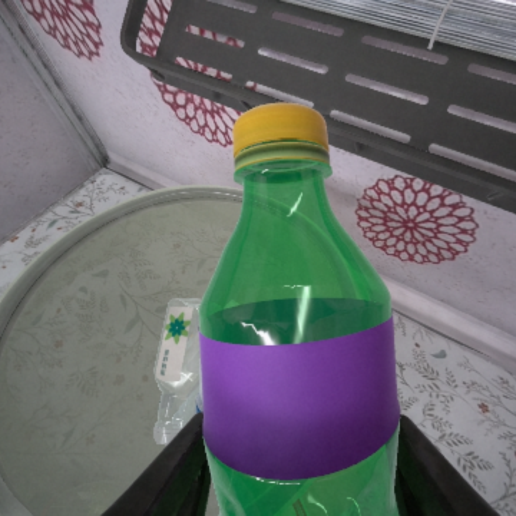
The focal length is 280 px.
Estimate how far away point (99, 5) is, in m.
0.398
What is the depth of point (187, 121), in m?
0.491
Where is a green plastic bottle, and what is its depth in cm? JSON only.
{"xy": [270, 430], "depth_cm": 6.3}
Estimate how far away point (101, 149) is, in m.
0.712
